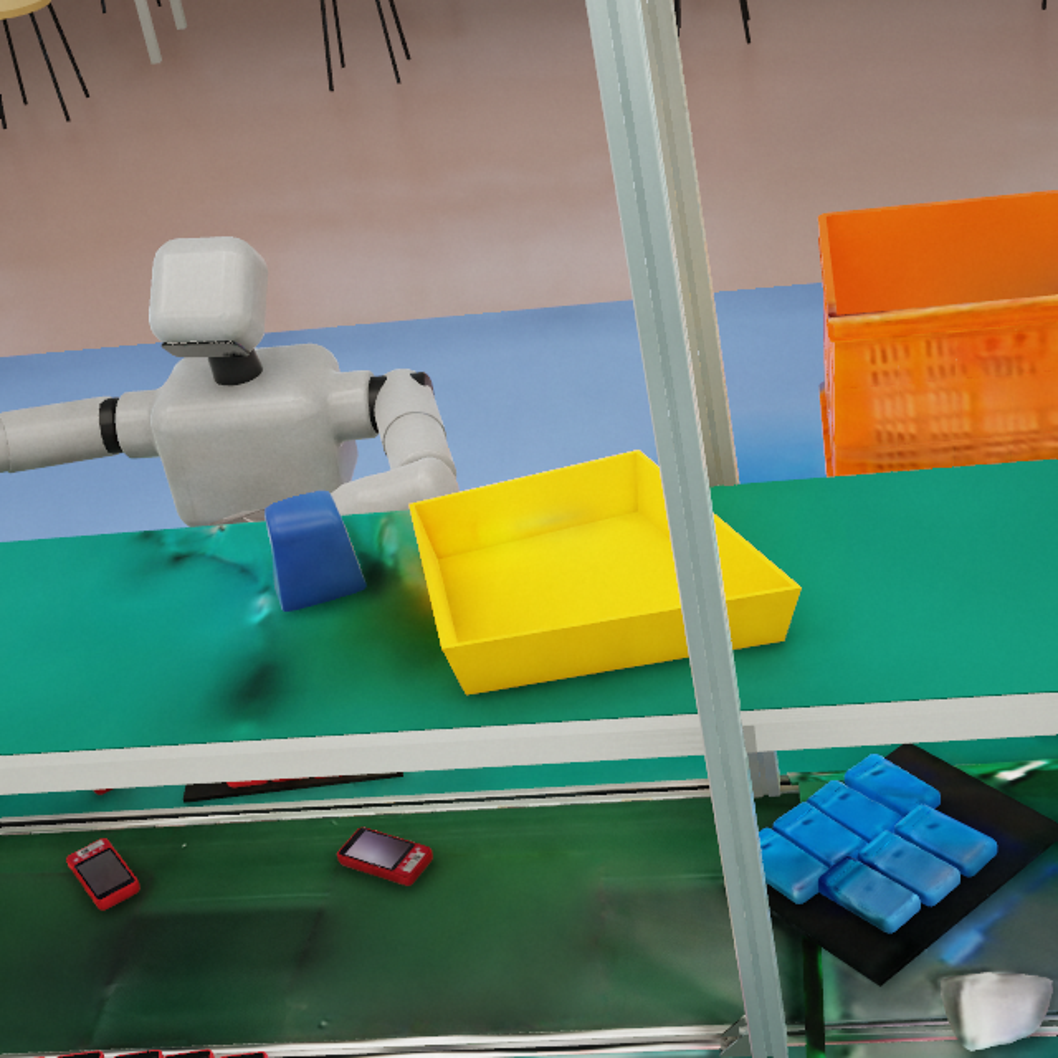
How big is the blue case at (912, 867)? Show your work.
Physical size ≈ 11.7 cm
Edge pixels: (872, 841), (949, 892)
Size in the image = √((949 - 872)² + (892 - 841)²) = 92 px
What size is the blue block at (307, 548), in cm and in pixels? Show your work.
Physical size ≈ 12.6 cm
Edge pixels: (291, 497), (325, 601)
Size in the image = √((325 - 291)² + (601 - 497)²) = 109 px
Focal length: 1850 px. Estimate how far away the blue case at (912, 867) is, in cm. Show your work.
Distance = focal length × physical size / size in the image = 1850 × 11.7 / 92 = 235.3 cm
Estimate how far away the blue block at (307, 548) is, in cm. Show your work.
Distance = focal length × physical size / size in the image = 1850 × 12.6 / 109 = 213.9 cm
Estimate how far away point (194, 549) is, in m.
2.281
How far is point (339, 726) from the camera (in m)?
1.941
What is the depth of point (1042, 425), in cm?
334.8
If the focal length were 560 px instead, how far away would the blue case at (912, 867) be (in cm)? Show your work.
Distance = focal length × physical size / size in the image = 560 × 11.7 / 92 = 71.2 cm
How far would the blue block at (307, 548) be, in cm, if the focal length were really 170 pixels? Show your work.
Distance = focal length × physical size / size in the image = 170 × 12.6 / 109 = 19.7 cm
